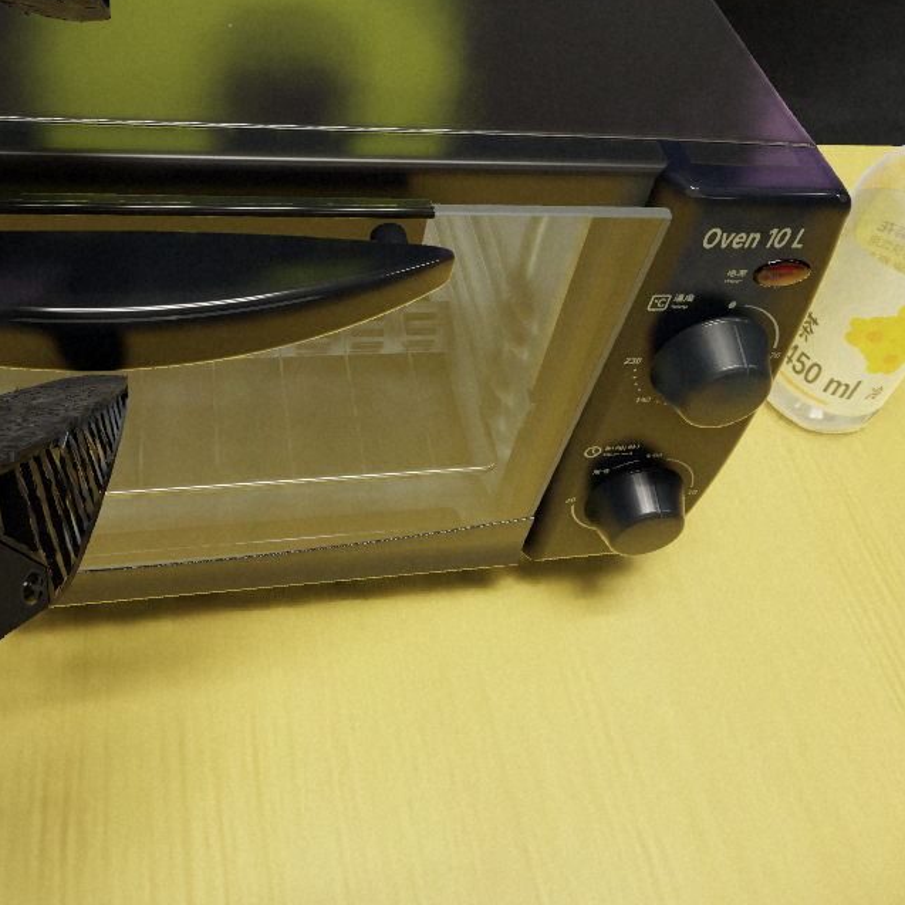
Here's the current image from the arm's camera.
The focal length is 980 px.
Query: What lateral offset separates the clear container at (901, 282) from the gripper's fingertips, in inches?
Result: right by 9.0
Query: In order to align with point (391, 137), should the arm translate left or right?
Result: right
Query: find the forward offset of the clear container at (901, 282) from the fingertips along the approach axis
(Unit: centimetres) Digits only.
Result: 23.0
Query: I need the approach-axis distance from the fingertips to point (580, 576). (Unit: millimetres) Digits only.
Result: 196
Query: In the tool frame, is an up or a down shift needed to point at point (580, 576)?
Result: down
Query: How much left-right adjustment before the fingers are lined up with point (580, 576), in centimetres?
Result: right by 9.7
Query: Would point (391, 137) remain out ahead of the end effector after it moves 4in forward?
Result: no
